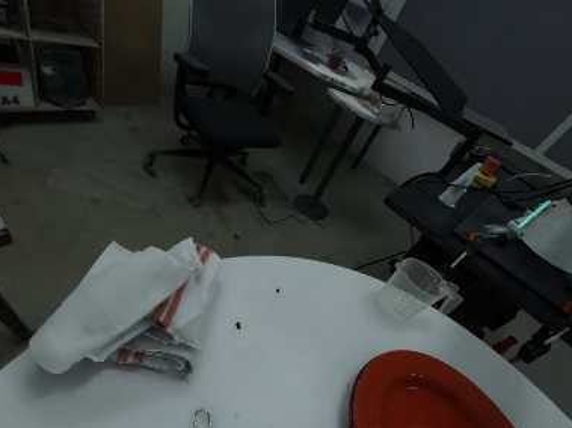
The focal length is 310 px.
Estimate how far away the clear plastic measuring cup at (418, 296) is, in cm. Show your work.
Real size: about 10.3 cm
Opposite edges: (401, 320), (436, 273)
Size in the image = sqrt((436 - 401)^2 + (320 - 273)^2) = 59 px
Distance = focal length * real size / size in the image = 310 * 10.3 / 59 = 54.1 cm
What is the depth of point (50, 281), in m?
1.163
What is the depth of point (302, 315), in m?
0.487
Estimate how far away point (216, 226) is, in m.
1.686
